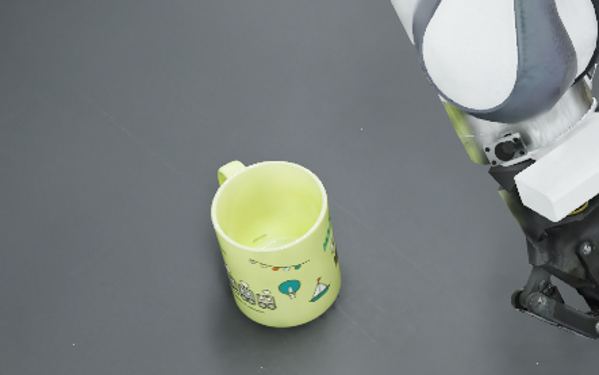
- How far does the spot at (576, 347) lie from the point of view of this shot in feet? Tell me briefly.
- I'd say 5.3 ft.
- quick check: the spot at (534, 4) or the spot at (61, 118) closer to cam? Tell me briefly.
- The spot at (534, 4) is closest.
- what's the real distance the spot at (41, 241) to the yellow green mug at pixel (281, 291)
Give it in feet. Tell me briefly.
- 0.8 ft or so.
